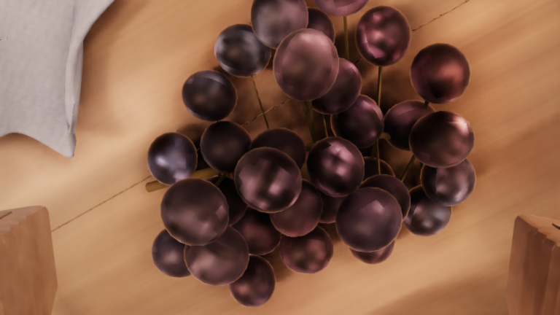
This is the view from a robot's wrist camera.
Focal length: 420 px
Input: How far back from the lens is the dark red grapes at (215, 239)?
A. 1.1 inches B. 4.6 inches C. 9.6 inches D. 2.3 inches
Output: B
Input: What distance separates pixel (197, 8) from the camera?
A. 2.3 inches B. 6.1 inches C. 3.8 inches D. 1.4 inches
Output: B
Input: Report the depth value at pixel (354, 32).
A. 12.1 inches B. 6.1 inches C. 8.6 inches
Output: B
